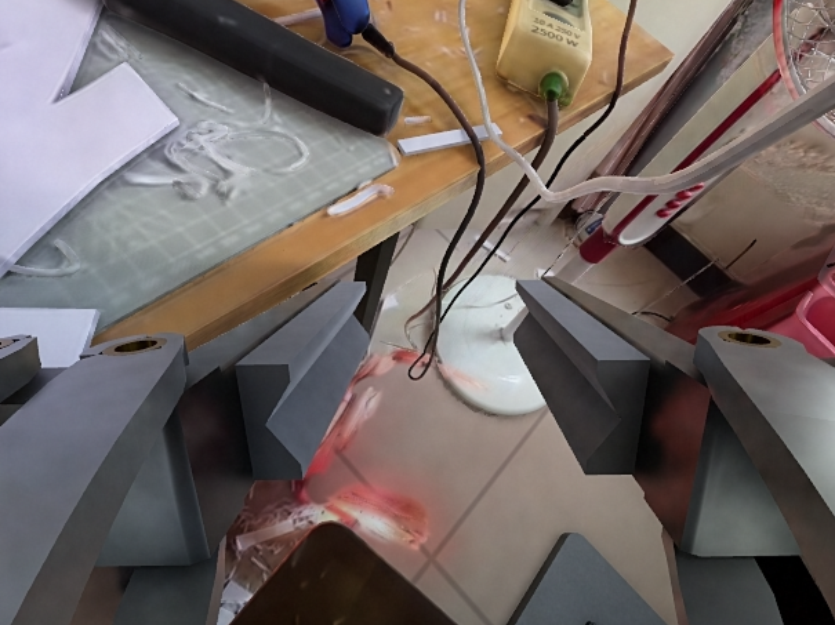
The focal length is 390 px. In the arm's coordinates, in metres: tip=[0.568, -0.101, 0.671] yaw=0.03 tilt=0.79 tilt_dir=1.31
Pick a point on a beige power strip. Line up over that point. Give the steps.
Beige power strip: pixel (562, 29)
Spot straight below the gripper: (333, 485)
Offset right in the picture ≈ 0.082 m
Offset up in the picture ≈ 0.207 m
Picture right, in the arm's axes = (cos(yaw), sin(yaw)) = (cos(0.03), sin(0.03)) = (1.000, 0.030)
Picture up, in the arm's axes = (-sin(yaw), cos(yaw)) = (-0.030, 1.000)
Move = offset right × picture right + offset up × picture up = 0.082 × (1.000, 0.030) + 0.207 × (-0.030, 1.000) = (0.076, 0.209) m
New position = tip + move = (0.568, -0.101) + (0.076, 0.209) = (0.644, 0.108) m
Length of the move = √(0.076² + 0.209²) = 0.222 m
Already lined up (within 0.02 m)? 0.222 ≥ 0.02, so no
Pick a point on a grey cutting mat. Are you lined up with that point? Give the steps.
Grey cutting mat: pixel (163, 235)
Spot straight below the gripper: (333, 485)
Offset right in the picture ≈ -0.094 m
Offset up in the picture ≈ 0.037 m
Picture right, in the arm's axes = (cos(yaw), sin(yaw)) = (cos(0.03), sin(0.03)) = (1.000, 0.030)
Picture up, in the arm's axes = (-sin(yaw), cos(yaw)) = (-0.030, 1.000)
Move = offset right × picture right + offset up × picture up = -0.094 × (1.000, 0.030) + 0.037 × (-0.030, 1.000) = (-0.095, 0.034) m
New position = tip + move = (0.568, -0.101) + (-0.095, 0.034) = (0.473, -0.067) m
Length of the move = √((-0.095)² + 0.034²) = 0.101 m
Lined up (within 0.02 m)? 0.101 ≥ 0.02, so no
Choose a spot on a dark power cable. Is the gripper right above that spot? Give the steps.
Dark power cable: pixel (446, 257)
Spot straight below the gripper: (333, 485)
Offset right in the picture ≈ 0.034 m
Offset up in the picture ≈ 0.093 m
Picture right, in the arm's axes = (cos(yaw), sin(yaw)) = (cos(0.03), sin(0.03)) = (1.000, 0.030)
Picture up, in the arm's axes = (-sin(yaw), cos(yaw)) = (-0.030, 1.000)
Move = offset right × picture right + offset up × picture up = 0.034 × (1.000, 0.030) + 0.093 × (-0.030, 1.000) = (0.031, 0.094) m
New position = tip + move = (0.568, -0.101) + (0.031, 0.094) = (0.599, -0.007) m
Length of the move = √(0.031² + 0.094²) = 0.099 m
Lined up (within 0.02 m)? 0.099 ≥ 0.02, so no
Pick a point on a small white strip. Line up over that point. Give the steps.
Small white strip: pixel (435, 145)
Spot straight below the gripper: (333, 485)
Offset right in the picture ≈ 0.010 m
Offset up in the picture ≈ 0.118 m
Picture right, in the arm's axes = (cos(yaw), sin(yaw)) = (cos(0.03), sin(0.03)) = (1.000, 0.030)
Picture up, in the arm's axes = (-sin(yaw), cos(yaw)) = (-0.030, 1.000)
Move = offset right × picture right + offset up × picture up = 0.010 × (1.000, 0.030) + 0.118 × (-0.030, 1.000) = (0.006, 0.118) m
New position = tip + move = (0.568, -0.101) + (0.006, 0.118) = (0.574, 0.017) m
Length of the move = √(0.006² + 0.118²) = 0.118 m
Already lined up (within 0.02 m)? 0.118 ≥ 0.02, so no
